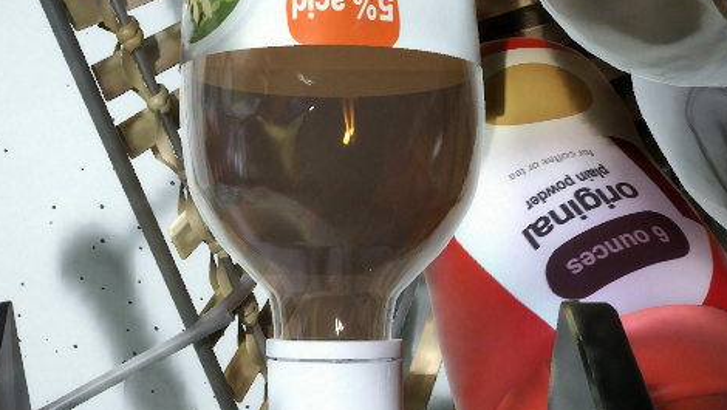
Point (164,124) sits 269 mm from the camera.
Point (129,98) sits 360 mm from the camera.
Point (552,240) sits 252 mm from the camera.
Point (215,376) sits 281 mm from the camera.
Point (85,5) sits 253 mm from the camera.
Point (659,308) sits 240 mm from the camera.
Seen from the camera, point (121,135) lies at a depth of 261 mm.
